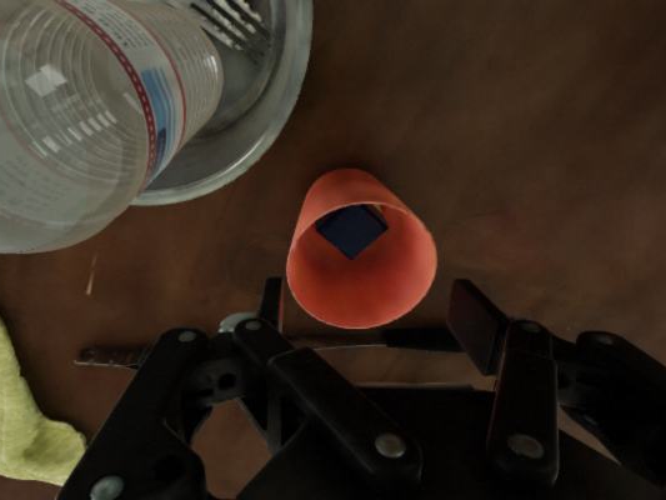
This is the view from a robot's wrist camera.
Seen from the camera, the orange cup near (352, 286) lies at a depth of 25 centimeters.
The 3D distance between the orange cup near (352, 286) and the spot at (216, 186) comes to 11 centimeters.
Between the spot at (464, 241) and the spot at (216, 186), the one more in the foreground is the spot at (216, 186).
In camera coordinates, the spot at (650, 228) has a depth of 31 centimeters.
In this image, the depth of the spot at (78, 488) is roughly 7 centimeters.
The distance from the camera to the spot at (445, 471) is 8 centimeters.
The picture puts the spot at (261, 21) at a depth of 21 centimeters.
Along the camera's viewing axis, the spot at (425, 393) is 10 centimeters out.
